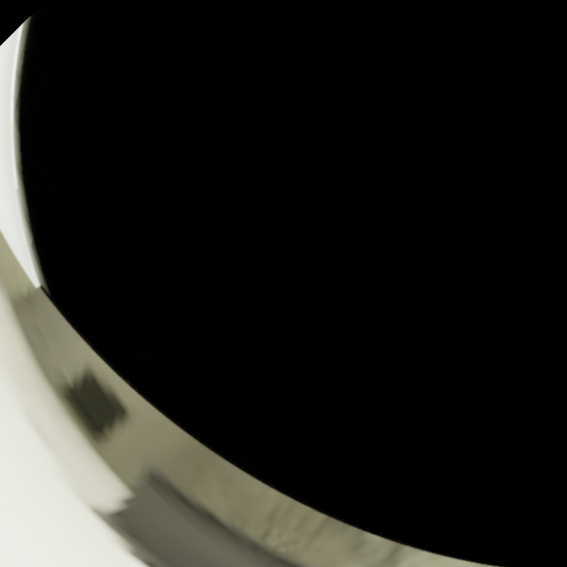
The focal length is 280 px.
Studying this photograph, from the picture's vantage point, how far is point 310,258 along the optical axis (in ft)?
1.470

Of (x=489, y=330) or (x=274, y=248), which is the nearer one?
(x=489, y=330)

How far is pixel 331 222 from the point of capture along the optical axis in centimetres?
40.4

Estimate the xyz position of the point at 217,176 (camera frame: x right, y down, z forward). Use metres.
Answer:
(-0.120, -0.198, 0.474)

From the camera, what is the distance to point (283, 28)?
300 millimetres

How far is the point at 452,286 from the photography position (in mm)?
341

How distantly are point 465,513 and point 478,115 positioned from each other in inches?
38.31

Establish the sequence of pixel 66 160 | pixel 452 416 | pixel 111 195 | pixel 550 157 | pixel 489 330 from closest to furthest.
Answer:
pixel 550 157 < pixel 489 330 < pixel 452 416 < pixel 111 195 < pixel 66 160

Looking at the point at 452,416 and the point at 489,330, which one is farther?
the point at 452,416

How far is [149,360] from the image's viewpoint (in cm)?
101.5

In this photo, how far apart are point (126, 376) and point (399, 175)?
1602 mm

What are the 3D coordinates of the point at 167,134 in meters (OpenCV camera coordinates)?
(-0.245, -0.319, 0.494)

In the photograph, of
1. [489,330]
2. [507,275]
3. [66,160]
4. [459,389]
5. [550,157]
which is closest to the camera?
[550,157]

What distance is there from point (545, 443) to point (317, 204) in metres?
0.651

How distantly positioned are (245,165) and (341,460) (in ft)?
2.468

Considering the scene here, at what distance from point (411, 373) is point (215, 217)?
1.521ft

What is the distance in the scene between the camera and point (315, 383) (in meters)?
0.561

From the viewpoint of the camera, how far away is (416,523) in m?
0.617

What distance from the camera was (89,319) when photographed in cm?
132.4

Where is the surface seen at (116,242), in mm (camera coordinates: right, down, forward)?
(-537, -145, 774)

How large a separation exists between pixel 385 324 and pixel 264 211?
274mm

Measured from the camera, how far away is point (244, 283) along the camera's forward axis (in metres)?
0.548

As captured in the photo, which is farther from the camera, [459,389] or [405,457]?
[405,457]
